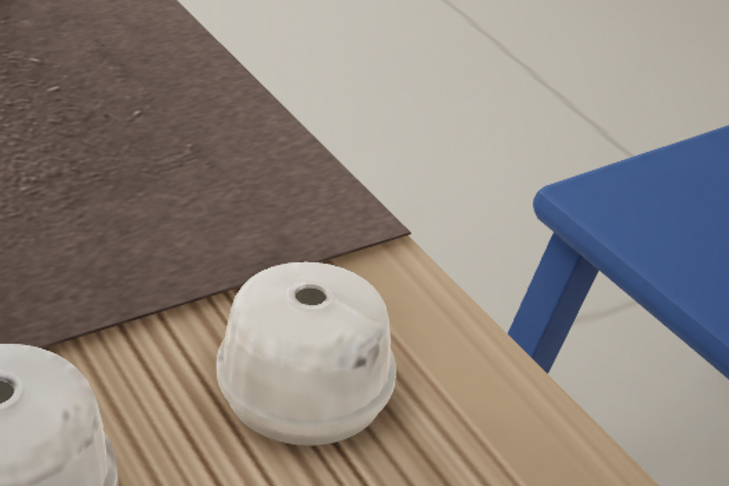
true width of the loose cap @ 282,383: 5 centimeters
